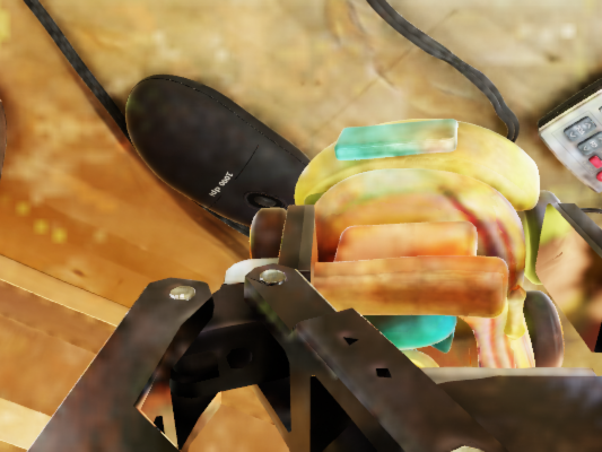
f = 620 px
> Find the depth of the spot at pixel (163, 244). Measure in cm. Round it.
40 cm.
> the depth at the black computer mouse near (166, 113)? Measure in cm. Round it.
30 cm.
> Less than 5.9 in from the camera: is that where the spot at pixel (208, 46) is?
No.
